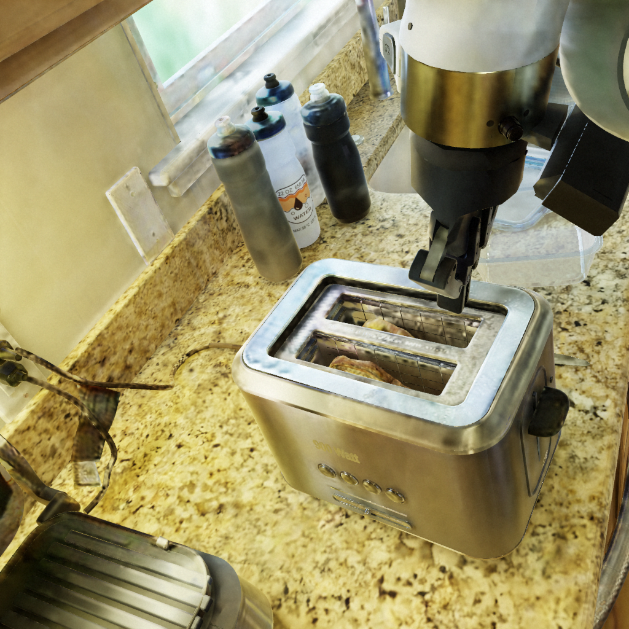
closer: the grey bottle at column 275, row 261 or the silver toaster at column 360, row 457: the silver toaster
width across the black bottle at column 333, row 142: 7.2 cm
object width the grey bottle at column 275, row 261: 7.0 cm
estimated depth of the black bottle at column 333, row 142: 97.8 cm
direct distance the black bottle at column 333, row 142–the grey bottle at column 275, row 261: 20.3 cm
